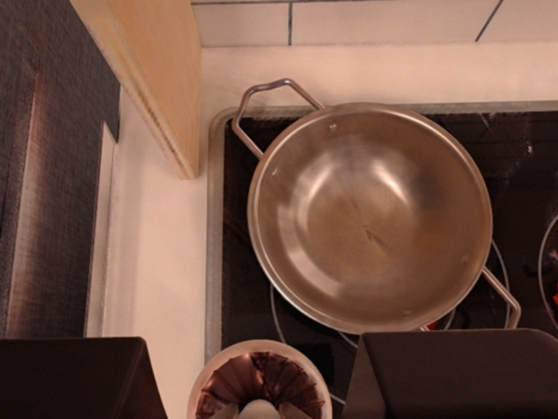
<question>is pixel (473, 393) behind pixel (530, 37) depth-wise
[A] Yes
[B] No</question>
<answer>B</answer>
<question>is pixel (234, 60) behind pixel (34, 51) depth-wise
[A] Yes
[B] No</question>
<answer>B</answer>
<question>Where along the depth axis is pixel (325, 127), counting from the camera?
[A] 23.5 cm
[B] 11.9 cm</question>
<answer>A</answer>
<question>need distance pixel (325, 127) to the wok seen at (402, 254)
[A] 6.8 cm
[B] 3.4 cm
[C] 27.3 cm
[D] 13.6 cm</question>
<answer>A</answer>
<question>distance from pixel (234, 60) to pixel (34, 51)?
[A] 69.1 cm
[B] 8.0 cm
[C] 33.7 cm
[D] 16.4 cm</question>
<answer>D</answer>
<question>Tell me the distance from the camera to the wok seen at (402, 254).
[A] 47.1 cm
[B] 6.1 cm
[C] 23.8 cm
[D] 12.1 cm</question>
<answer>C</answer>
